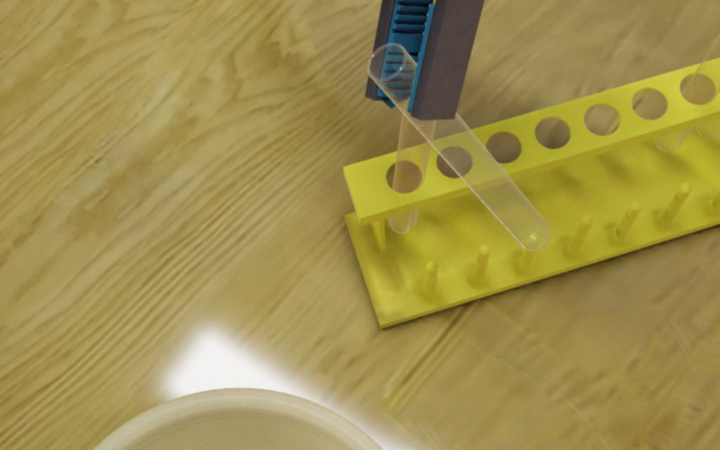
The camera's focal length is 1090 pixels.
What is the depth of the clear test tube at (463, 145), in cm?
49.0
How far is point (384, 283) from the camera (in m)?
0.714
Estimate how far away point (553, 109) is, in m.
0.667
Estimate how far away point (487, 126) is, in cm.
66.5
